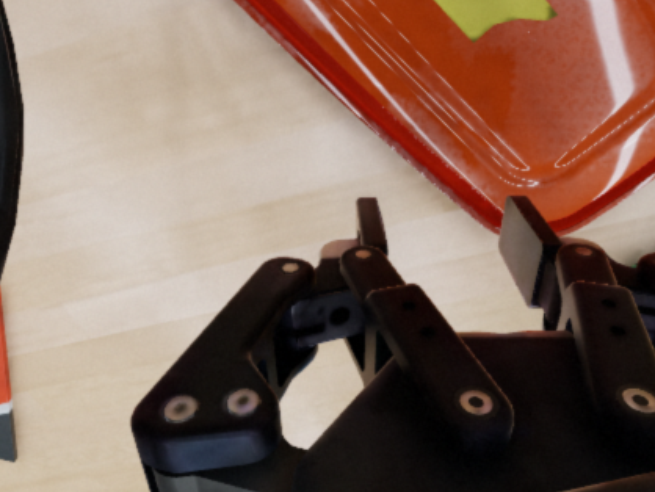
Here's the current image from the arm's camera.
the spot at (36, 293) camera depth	251 millimeters.
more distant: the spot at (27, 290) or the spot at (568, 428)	The spot at (27, 290).
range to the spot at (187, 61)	188 millimeters.
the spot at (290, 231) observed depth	227 millimeters.
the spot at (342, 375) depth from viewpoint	278 millimeters.
